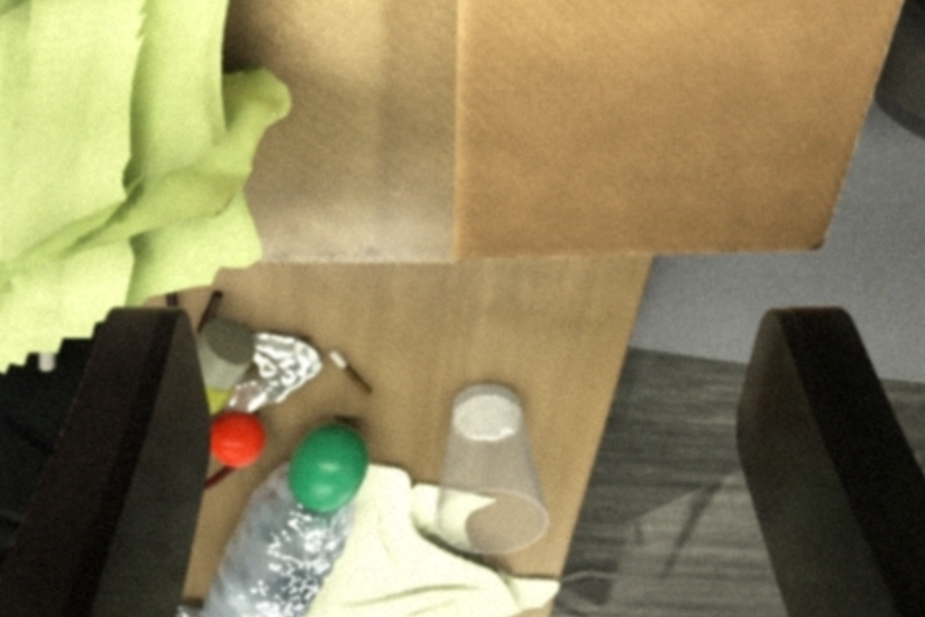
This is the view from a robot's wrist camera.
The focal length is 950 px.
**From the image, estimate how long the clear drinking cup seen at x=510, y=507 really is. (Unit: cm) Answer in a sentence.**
It's 12.6 cm long.

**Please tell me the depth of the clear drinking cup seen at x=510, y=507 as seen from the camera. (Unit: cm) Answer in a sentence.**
I'd say 74.7 cm.

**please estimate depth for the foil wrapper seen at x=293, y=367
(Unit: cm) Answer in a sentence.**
That's 74.2 cm.

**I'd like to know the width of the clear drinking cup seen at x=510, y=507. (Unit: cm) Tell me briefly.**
Something like 7.0 cm.

